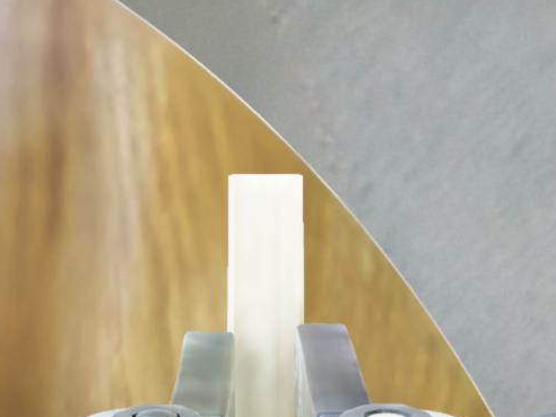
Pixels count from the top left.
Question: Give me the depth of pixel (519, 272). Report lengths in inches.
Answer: 45.1 inches

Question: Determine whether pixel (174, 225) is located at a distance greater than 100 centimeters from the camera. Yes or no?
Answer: no

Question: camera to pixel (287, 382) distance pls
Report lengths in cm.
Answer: 19.6 centimeters

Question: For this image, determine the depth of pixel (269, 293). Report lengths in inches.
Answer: 7.7 inches

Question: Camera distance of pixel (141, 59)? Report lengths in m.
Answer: 0.437 meters

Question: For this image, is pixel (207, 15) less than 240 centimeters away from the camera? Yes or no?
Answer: yes

